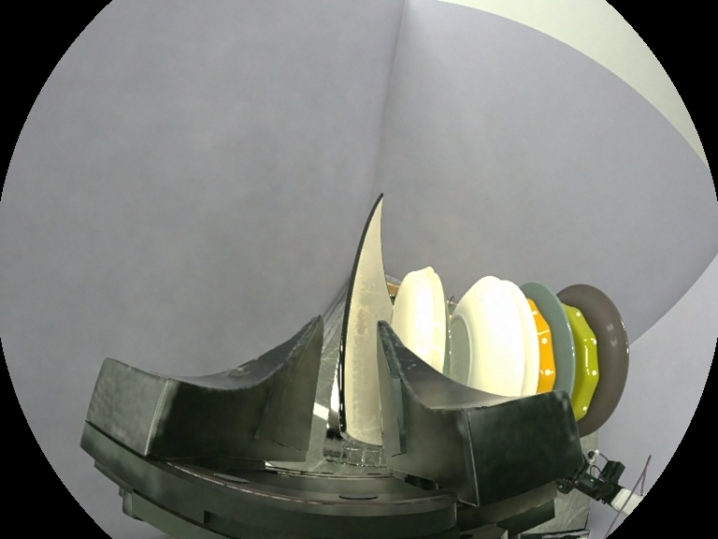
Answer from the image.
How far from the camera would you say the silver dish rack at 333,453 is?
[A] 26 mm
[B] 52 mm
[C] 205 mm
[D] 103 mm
[C] 205 mm
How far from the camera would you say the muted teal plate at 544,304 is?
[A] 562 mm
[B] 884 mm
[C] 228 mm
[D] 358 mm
[C] 228 mm
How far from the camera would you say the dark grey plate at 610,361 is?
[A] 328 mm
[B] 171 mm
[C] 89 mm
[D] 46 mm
[B] 171 mm
